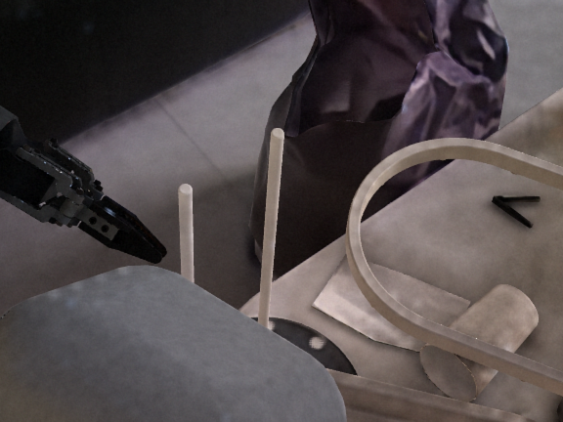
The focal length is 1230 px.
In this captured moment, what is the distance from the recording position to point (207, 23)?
181.0 cm

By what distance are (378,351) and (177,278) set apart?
71.2cm

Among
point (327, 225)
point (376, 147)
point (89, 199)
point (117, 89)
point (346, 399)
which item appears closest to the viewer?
point (89, 199)

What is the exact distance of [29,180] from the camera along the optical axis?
827mm

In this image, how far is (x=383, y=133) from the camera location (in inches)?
50.95

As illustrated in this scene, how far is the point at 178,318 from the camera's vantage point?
54.2 cm

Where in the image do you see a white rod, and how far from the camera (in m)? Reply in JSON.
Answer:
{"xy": [275, 137], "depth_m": 0.888}

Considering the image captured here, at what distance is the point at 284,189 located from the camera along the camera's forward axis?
5.089ft

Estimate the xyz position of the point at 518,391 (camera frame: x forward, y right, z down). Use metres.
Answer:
(1.257, 0.242, 0.184)

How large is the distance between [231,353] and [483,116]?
0.968 metres

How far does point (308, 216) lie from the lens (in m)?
1.558

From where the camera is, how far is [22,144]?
0.864 meters

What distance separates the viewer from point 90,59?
170.4 centimetres

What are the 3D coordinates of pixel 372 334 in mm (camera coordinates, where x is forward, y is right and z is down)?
(1279, 95, 129)

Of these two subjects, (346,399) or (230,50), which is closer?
(346,399)

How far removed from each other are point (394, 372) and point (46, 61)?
27.03 inches

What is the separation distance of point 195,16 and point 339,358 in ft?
2.296

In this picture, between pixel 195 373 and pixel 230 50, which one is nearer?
pixel 195 373
